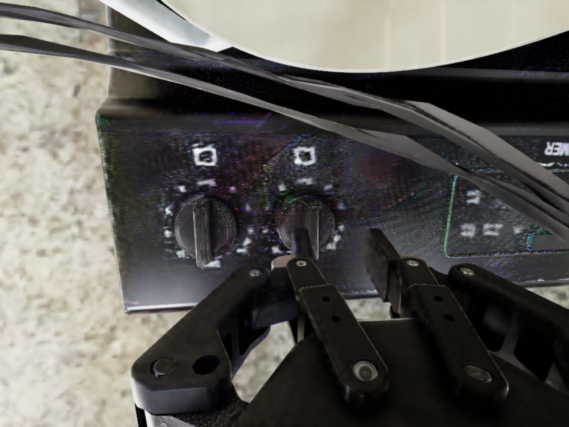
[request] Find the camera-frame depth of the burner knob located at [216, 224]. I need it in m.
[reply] 0.218m, roughly.
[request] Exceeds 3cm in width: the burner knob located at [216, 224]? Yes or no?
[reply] yes
